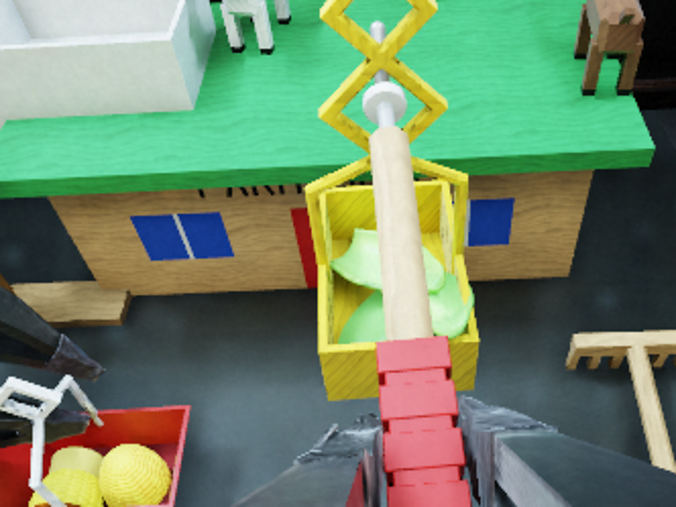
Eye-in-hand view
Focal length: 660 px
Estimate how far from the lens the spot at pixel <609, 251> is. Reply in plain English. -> Looking through the camera, the spot at pixel <609, 251> is about 19.4 inches away.
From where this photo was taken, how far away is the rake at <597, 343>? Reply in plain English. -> The range from the camera to the rake at <597, 343> is 15.6 inches.
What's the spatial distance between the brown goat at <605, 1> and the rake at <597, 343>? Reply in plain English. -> The rake at <597, 343> lies at a distance from the brown goat at <605, 1> of about 7.5 inches.
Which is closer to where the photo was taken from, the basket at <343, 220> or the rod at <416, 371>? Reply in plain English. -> Of the rod at <416, 371> and the basket at <343, 220>, the one nearer the lens is the rod.
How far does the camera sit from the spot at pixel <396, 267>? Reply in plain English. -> The photo places the spot at pixel <396, 267> at a depth of 6.3 inches.
